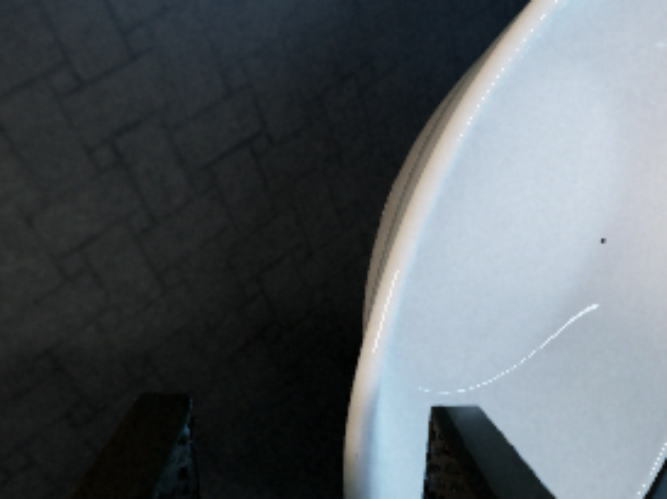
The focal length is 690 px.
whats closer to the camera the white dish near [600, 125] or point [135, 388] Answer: point [135, 388]
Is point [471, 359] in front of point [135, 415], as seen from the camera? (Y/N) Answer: N.
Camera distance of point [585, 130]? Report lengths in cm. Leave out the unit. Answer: 15
